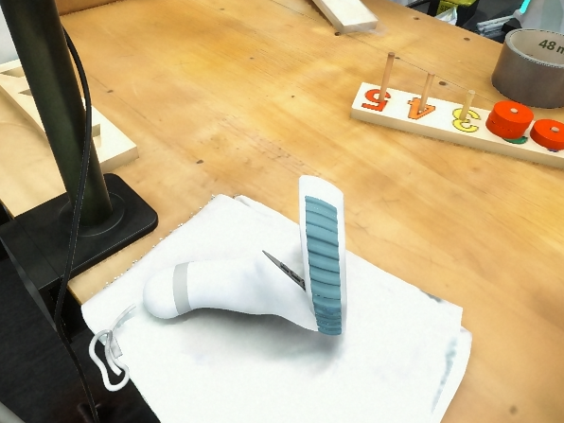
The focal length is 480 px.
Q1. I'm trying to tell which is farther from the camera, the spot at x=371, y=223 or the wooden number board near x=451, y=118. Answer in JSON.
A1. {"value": "wooden number board near x=451, y=118"}

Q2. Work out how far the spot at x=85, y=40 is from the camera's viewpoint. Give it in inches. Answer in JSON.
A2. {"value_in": 22.5}

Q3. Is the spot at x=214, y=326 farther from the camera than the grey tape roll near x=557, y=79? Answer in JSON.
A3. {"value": false}

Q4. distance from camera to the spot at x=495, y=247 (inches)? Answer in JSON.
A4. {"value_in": 15.0}

